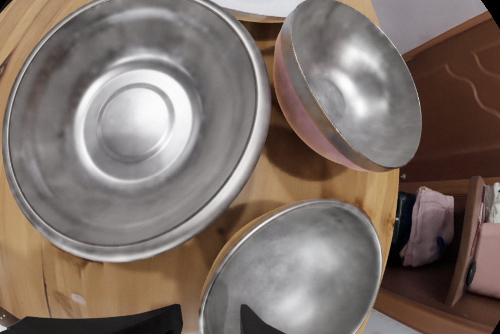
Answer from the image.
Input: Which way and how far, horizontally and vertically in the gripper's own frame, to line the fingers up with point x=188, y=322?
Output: Left: 2.5 centimeters, down: 3.9 centimeters.
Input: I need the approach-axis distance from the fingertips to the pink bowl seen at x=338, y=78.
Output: 5.7 centimeters.
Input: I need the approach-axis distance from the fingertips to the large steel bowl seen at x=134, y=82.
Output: 3.0 centimeters.
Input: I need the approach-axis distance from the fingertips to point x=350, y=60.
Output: 4.7 centimeters.
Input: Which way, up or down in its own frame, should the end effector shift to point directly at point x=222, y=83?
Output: Up.
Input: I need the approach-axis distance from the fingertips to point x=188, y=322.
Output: 4.0 centimeters.
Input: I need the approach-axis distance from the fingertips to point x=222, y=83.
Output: 2.3 centimeters.
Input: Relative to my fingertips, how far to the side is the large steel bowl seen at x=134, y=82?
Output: Left: 6.3 centimeters.
